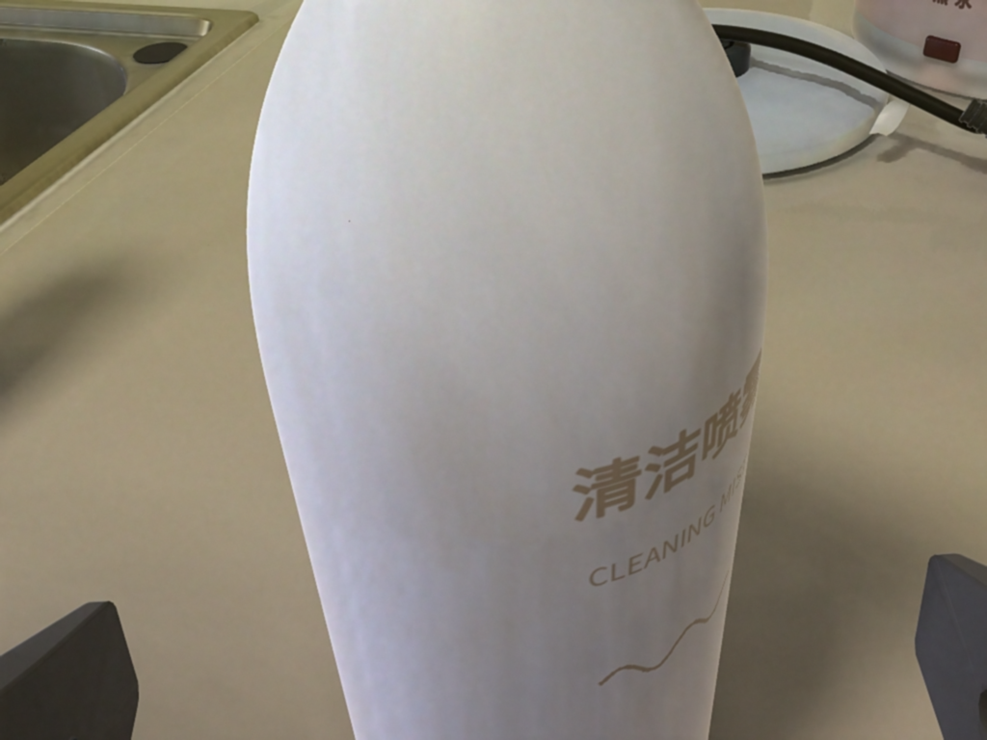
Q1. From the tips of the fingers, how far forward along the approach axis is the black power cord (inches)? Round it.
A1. 11 inches.

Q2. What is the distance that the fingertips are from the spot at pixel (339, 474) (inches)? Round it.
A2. 1 inch.

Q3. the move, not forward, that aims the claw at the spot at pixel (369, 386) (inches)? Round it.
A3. Left 1 inch, up 1 inch.

